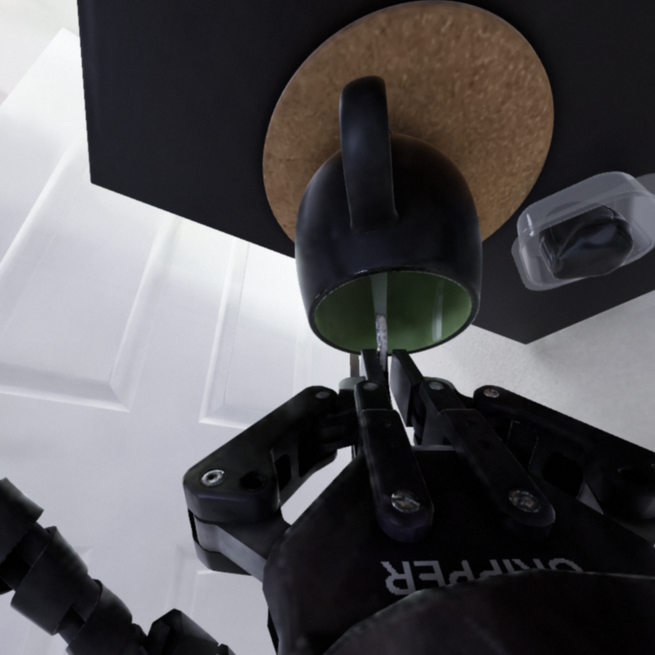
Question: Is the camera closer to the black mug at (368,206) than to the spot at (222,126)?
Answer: Yes.

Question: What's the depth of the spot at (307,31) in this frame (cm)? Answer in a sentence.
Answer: The depth of the spot at (307,31) is 17.2 centimetres.

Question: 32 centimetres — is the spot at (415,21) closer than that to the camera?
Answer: Yes.

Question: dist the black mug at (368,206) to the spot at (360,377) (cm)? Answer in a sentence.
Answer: As the crow flies, the black mug at (368,206) to the spot at (360,377) is 7.0 centimetres.

